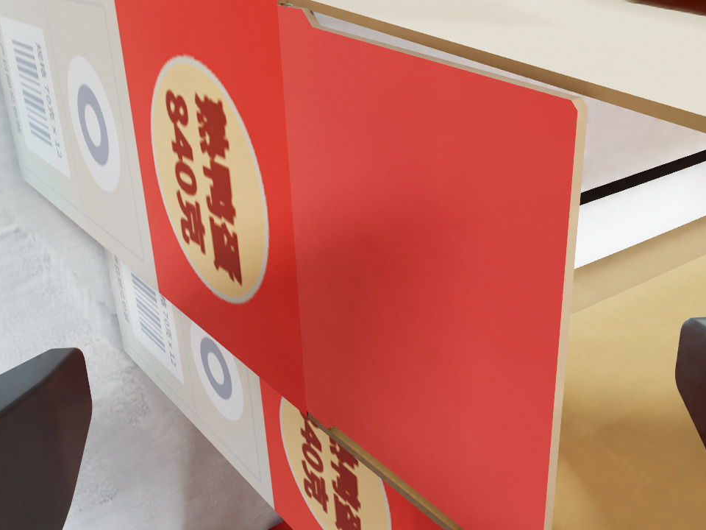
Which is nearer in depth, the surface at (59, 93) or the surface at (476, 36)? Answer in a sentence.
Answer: Comparing the surface at (59, 93) with the surface at (476, 36), the nearer to the camera is the surface at (476, 36).
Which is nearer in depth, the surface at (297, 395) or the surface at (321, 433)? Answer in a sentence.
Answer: Comparing the surface at (297, 395) with the surface at (321, 433), the nearer to the camera is the surface at (297, 395).
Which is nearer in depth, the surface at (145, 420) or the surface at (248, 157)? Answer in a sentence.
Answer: Comparing the surface at (145, 420) with the surface at (248, 157), the nearer to the camera is the surface at (248, 157).
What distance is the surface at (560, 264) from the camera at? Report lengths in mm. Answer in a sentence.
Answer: The surface at (560, 264) is at a depth of 95 millimeters.
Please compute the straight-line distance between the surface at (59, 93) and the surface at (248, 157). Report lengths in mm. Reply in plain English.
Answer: Straight-line distance, the surface at (59, 93) to the surface at (248, 157): 124 millimeters.
